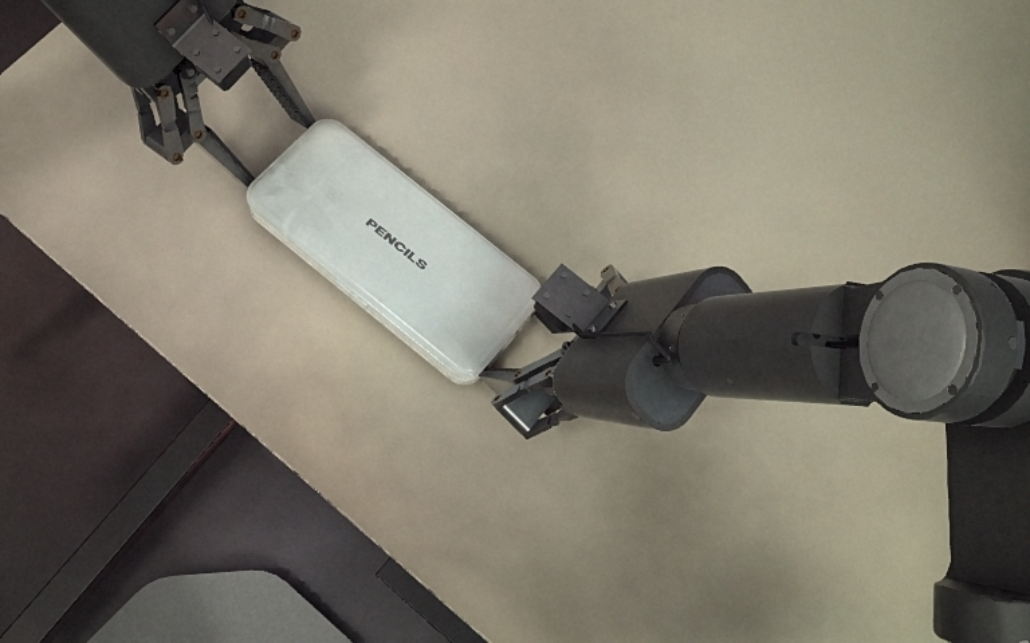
From end to end, how long is the white box? In m, please. Just the number.
0.202
I need the width of the white box. In m, please. Just the number.
0.091
Give me the range from the camera to the white box. In m, please. Just the number.
0.646
